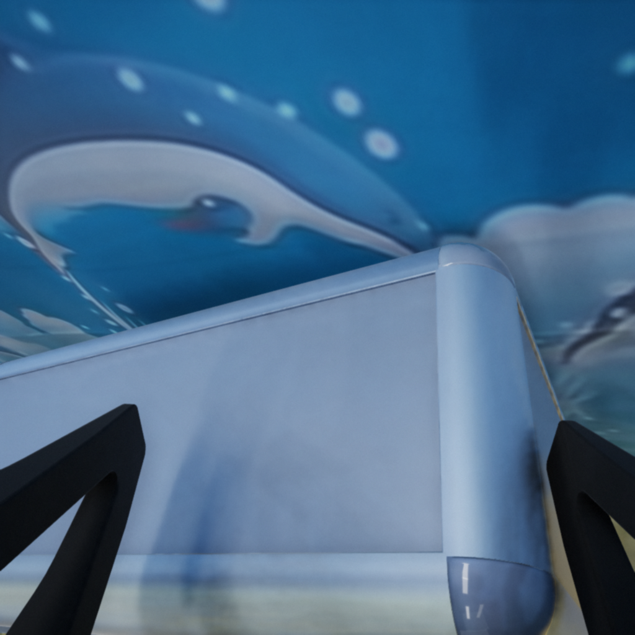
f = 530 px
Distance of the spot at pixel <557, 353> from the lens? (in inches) about 8.5 inches
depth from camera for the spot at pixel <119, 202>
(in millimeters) about 196 millimeters
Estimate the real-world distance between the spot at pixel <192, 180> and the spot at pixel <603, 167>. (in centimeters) about 12.4 centimeters
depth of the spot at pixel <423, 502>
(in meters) about 0.101 meters
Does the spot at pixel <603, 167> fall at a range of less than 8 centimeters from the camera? no
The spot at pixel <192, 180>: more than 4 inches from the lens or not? yes
